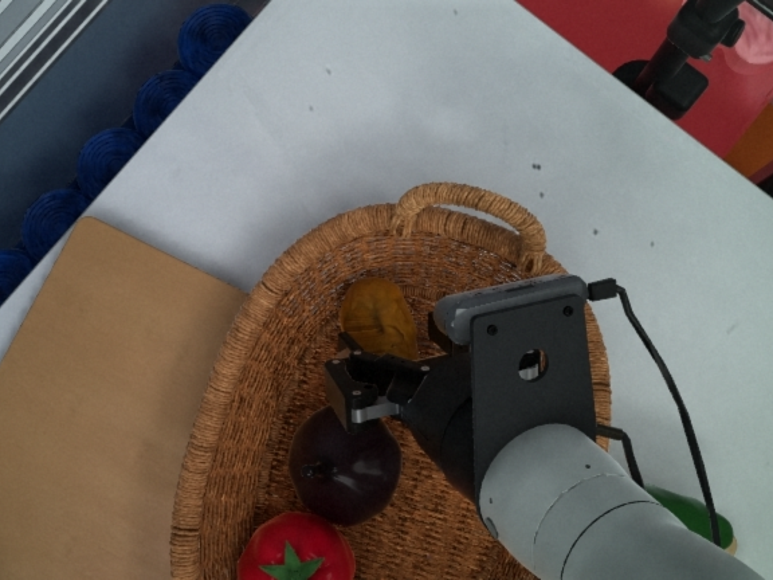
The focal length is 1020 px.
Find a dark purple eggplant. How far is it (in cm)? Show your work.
Location: (346, 469)
Endpoints: (288, 452), (398, 481)
Apparent size = √((398 − 288)² + (481 − 452)²) = 114 px
True size ≈ 8.4 cm
Distance = focal length × true size ÷ apparent size = 1020 × 8.4 ÷ 114 = 75.2 cm
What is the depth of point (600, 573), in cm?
46.1
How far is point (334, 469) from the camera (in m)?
0.707
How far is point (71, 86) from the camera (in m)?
1.138
